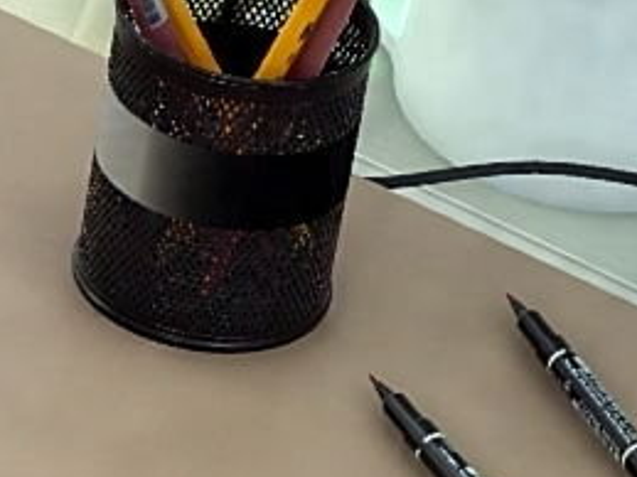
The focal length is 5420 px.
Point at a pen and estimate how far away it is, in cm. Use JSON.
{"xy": [328, 18], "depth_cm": 161.7}
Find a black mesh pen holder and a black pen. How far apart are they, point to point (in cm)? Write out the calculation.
Black mesh pen holder: pixel (306, 185), depth ≈ 165.2 cm
Black pen: pixel (581, 392), depth ≈ 166.8 cm
Offset in the image plane ≈ 10.6 cm
Depth offset = 166.8 - 165.2 = 1.6 cm
Distance = sqrt(offset in the image plane^2 + depth offset^2) = sqrt(10.6^2 + 1.6^2) = 10.7 cm
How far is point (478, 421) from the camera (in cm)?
166.0
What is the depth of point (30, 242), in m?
1.707
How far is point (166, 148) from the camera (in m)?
1.641
